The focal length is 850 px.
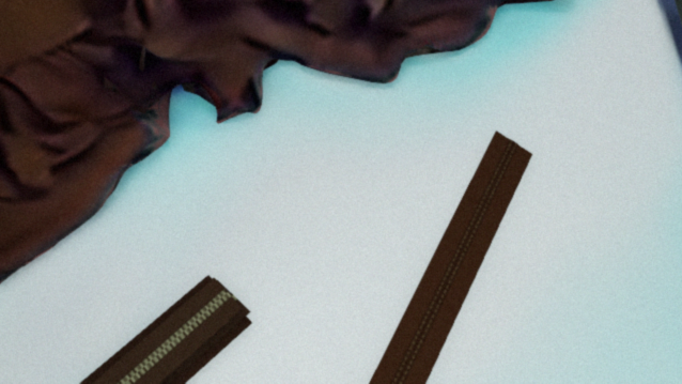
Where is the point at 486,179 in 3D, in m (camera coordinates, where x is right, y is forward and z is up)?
(0.084, 0.491, 0.007)

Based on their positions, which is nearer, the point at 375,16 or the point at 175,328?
the point at 175,328

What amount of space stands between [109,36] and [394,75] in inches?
6.76

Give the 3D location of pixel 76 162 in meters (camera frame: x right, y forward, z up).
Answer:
(-0.143, 0.461, 0.016)

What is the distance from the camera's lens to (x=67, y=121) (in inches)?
18.14

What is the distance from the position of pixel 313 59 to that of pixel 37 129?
0.551 feet

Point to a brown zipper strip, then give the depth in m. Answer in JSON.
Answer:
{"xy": [480, 201], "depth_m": 0.483}

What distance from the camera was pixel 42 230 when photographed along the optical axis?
0.46 metres

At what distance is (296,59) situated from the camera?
527 millimetres

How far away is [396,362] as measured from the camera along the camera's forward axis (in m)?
0.43

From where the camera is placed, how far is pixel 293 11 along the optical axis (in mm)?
518

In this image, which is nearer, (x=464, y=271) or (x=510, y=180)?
(x=464, y=271)

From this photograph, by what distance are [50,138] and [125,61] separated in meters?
0.06

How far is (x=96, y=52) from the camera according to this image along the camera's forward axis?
0.45 meters

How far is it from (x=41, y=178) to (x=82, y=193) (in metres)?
0.02

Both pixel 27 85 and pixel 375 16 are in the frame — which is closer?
pixel 27 85

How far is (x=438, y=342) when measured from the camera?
440 mm

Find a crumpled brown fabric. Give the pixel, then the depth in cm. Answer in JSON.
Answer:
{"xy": [226, 46], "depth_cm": 50.0}

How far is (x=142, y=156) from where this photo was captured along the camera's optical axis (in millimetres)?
486
